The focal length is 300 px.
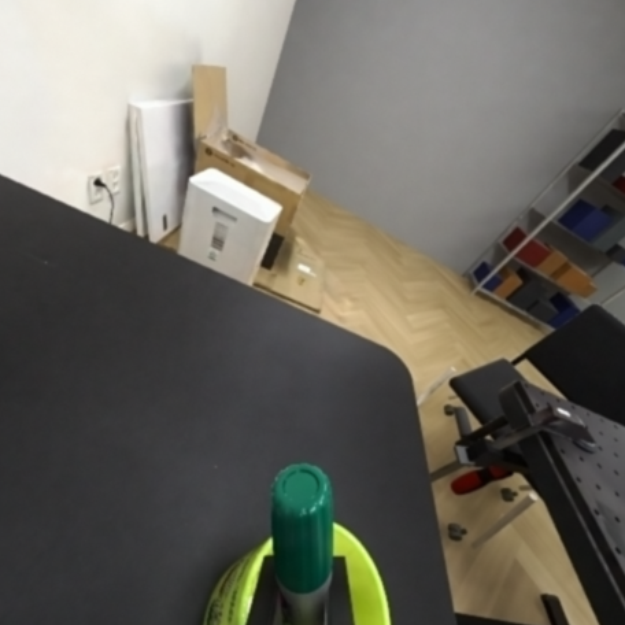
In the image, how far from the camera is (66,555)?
0.181 metres

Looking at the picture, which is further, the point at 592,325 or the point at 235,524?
the point at 592,325

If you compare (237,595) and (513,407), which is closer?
(237,595)

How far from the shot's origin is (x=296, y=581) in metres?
0.070

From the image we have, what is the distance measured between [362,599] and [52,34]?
136.9cm

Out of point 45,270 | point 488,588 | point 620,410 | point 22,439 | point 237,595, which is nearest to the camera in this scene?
point 237,595

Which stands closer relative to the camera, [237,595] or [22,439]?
[237,595]

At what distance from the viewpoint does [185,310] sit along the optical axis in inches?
14.83

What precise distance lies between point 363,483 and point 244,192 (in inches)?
50.39

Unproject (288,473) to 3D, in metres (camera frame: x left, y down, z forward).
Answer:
(0.006, 0.042, 0.072)

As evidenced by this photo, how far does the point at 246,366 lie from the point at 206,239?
1084 millimetres

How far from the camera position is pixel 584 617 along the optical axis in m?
1.082

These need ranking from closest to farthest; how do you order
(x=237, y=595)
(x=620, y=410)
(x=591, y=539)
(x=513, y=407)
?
(x=237, y=595), (x=591, y=539), (x=513, y=407), (x=620, y=410)

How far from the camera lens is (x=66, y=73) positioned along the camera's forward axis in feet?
3.153

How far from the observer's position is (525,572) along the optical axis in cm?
112.0

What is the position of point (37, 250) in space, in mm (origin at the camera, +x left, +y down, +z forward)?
(311, -65, 348)

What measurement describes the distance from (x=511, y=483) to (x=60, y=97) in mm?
2427

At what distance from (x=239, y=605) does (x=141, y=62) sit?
5.467 ft

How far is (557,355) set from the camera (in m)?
1.249

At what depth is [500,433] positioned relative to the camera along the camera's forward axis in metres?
0.969

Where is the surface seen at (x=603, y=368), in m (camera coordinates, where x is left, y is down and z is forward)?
(-1.150, 0.234, 1.135)

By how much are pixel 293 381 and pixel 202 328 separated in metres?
0.131

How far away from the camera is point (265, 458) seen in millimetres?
281
